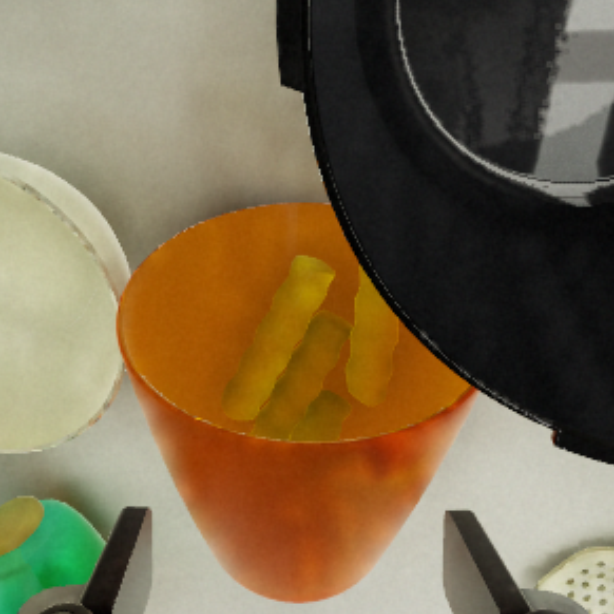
- the toy fry seen at (260,376) width across: 11 millimetres
- true distance the yellow toy fry seen at (302,359) to the toy fry seen at (260,376): 13 millimetres
- the toy fry seen at (260,376) length estimate: 50 millimetres
- the yellow toy fry seen at (302,359) z-depth: 168 millimetres
- the toy fry seen at (260,376) camera range: 165 millimetres
